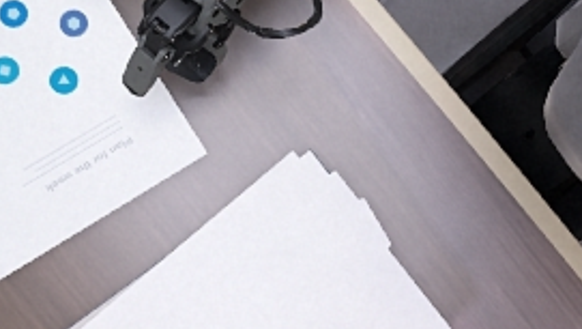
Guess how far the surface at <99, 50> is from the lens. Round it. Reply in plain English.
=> The camera is 80 cm from the surface at <99, 50>.
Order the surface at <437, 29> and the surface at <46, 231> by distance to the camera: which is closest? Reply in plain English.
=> It's the surface at <46, 231>.
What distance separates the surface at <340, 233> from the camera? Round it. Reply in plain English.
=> Maybe 79 cm.
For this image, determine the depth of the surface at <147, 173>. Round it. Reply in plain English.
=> The surface at <147, 173> sits about 79 cm away.
